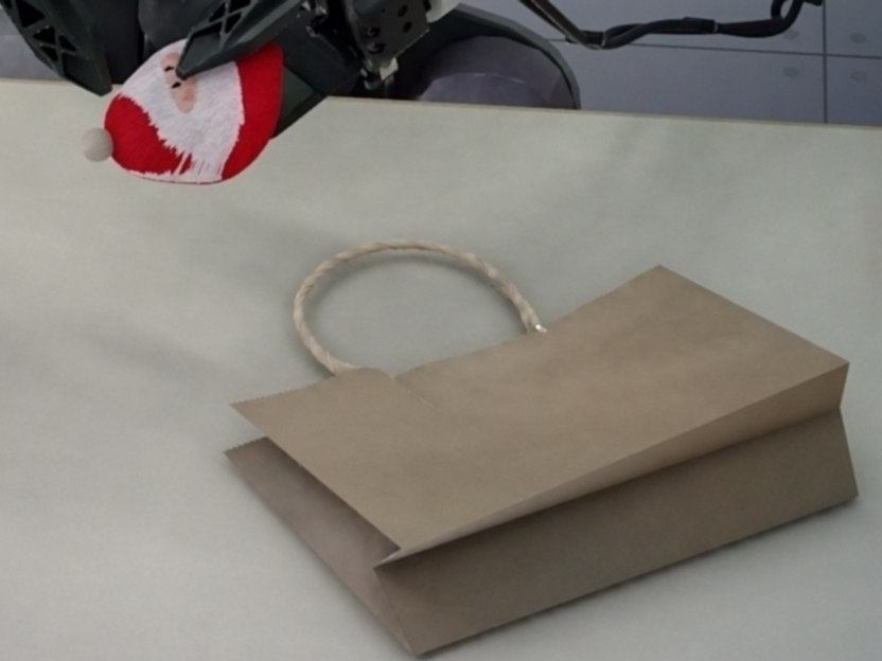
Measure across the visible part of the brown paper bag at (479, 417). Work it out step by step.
True size: about 22.1 cm
Edge pixels: (263, 495), (760, 316)
Size in the image = sqrt((760 - 263)^2 + (495 - 316)^2) = 528 px
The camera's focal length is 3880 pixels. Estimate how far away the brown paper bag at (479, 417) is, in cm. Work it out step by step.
Distance = focal length * true size / size in the image = 3880 * 22.1 / 528 = 162.4 cm
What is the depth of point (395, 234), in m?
1.739
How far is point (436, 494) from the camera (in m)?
1.526
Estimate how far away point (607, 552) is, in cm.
155.5
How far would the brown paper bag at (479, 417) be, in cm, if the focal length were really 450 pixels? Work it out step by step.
Distance = focal length * true size / size in the image = 450 * 22.1 / 528 = 18.8 cm
